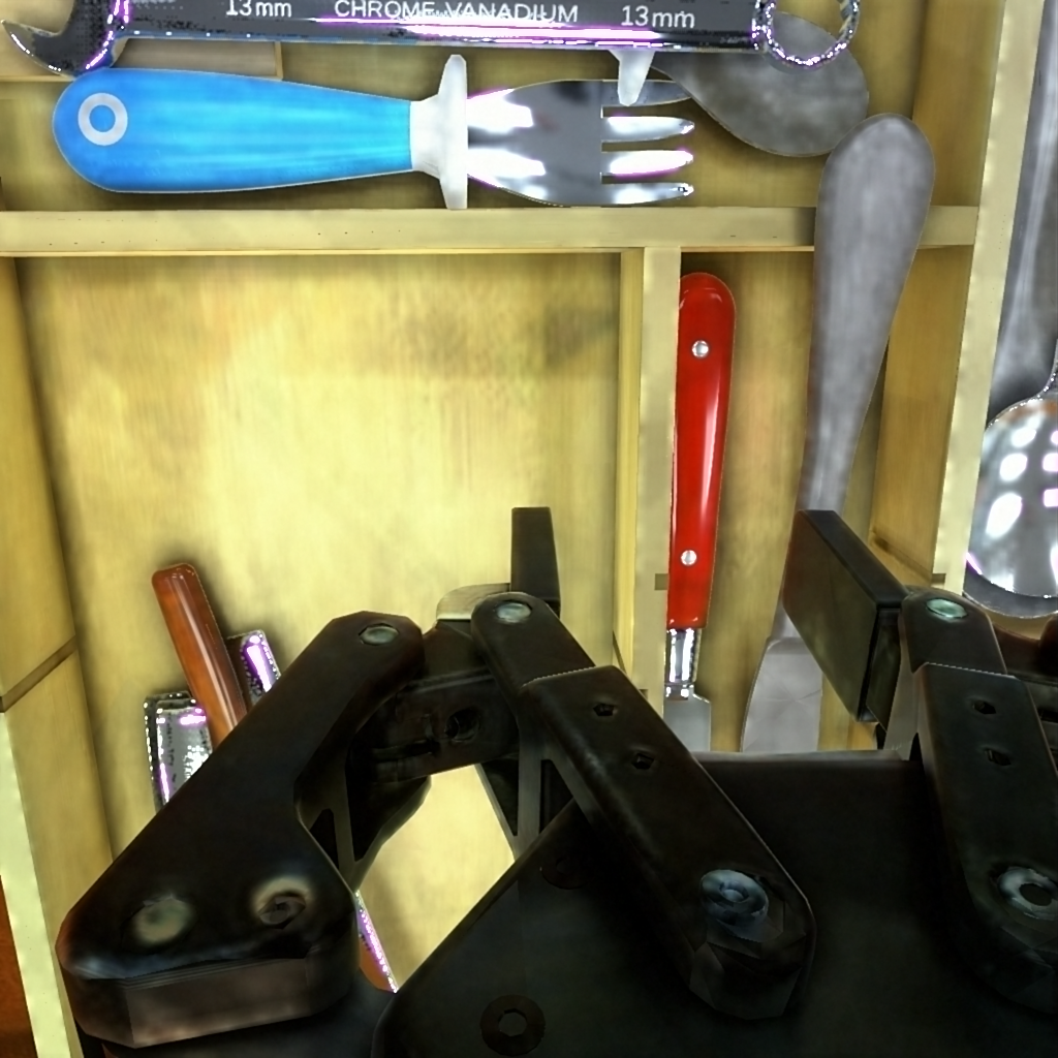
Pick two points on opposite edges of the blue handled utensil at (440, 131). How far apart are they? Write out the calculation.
Actual size: about 13.3 cm
Edge pixels: (52, 131), (689, 131)
Size in the image = 689 - 52 = 637 px
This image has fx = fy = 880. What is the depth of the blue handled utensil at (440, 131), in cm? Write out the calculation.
Distance = focal length * actual size / size in the image = 880 * 13.3 / 637 = 18.4 cm
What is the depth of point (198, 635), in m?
0.217
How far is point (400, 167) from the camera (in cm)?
18.7
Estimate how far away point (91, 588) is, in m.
0.222
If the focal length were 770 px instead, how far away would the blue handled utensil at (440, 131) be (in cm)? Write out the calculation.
Distance = focal length * actual size / size in the image = 770 * 13.3 / 637 = 16.1 cm
